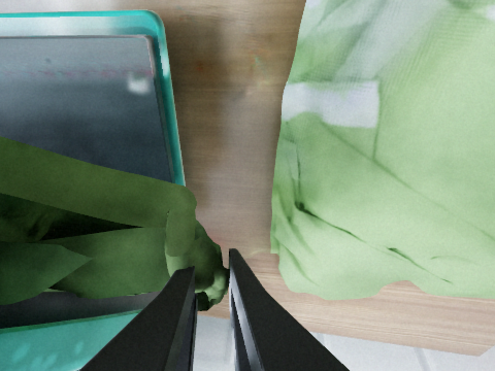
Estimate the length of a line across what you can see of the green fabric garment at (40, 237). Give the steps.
True size ≈ 4.6 cm
Edge pixels: (18, 301), (69, 157)
Size in pixels = √((69 - 18)² + (301 - 157)²) = 153 px
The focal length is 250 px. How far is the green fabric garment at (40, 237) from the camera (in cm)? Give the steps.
Distance from the camera = focal length × true size / size in pixels = 250 × 4.6 / 153 = 7.5 cm
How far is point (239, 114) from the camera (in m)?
0.21
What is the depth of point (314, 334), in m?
0.45
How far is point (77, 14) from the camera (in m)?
0.15
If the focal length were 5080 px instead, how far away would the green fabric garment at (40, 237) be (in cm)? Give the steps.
Distance from the camera = focal length × true size / size in pixels = 5080 × 4.6 / 153 = 152.7 cm
